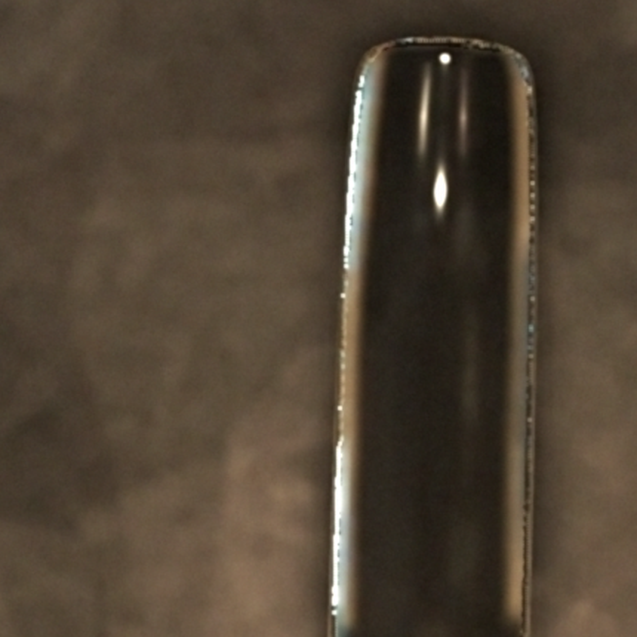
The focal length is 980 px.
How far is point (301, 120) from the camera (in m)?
0.079
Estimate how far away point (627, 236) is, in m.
0.081
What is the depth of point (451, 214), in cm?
7.6
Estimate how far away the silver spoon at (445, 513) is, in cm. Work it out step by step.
Physical span ≈ 1.6 cm
Edge pixels: (330, 511), (533, 516)
Span in the image = √((533 − 330)² + (516 − 511)²) = 203 px
Distance from the camera = focal length × physical span / span in the image = 980 × 1.6 / 203 = 7.7 cm
